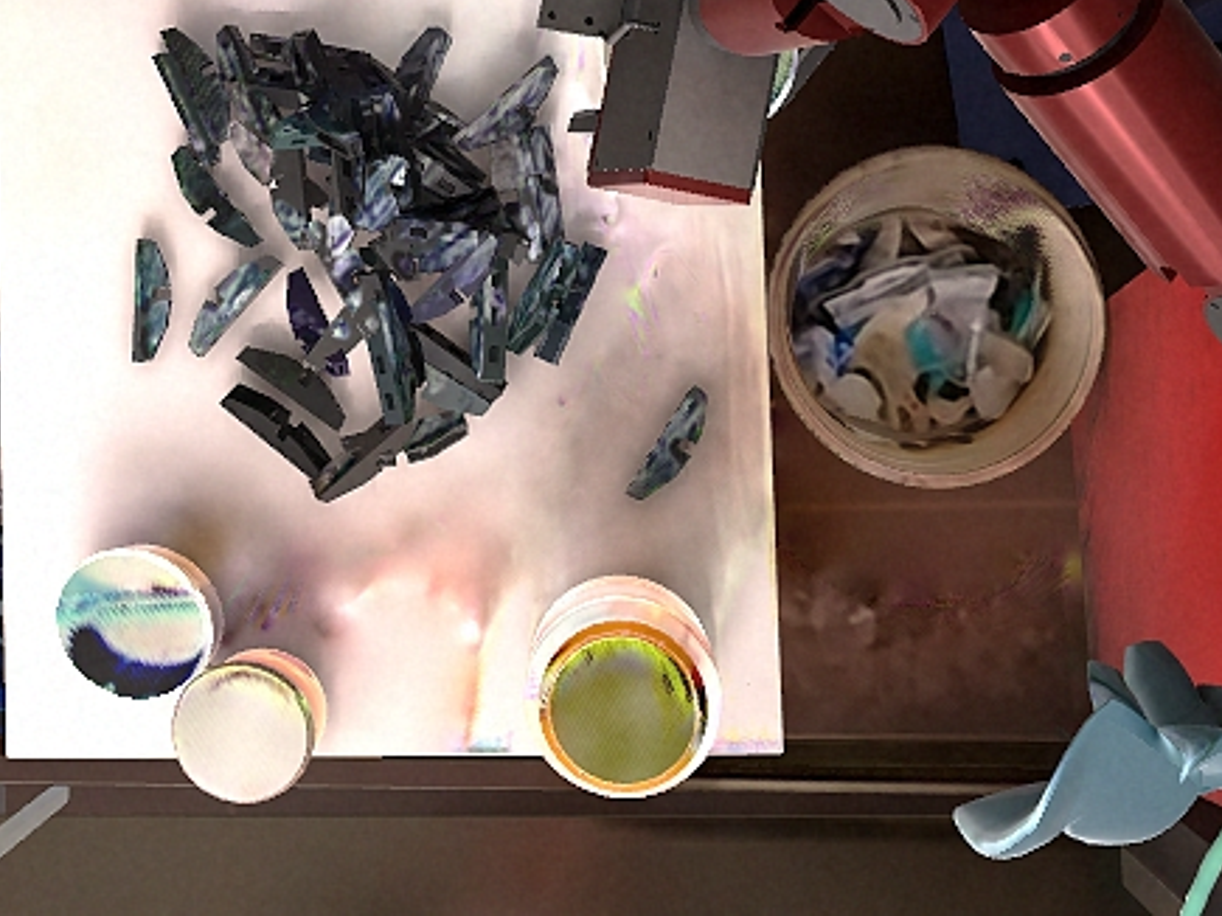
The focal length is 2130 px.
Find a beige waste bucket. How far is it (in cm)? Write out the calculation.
Location: (936, 293)
Edge pixels: (935, 146), (935, 488)
Size in pixels = 488 − 146 = 342 px
True size ≈ 27.9 cm
Distance = focal length × true size / size in pixels = 2130 × 27.9 / 342 = 173.8 cm
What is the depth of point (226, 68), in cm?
127.9
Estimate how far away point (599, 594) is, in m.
1.154
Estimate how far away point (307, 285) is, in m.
1.258
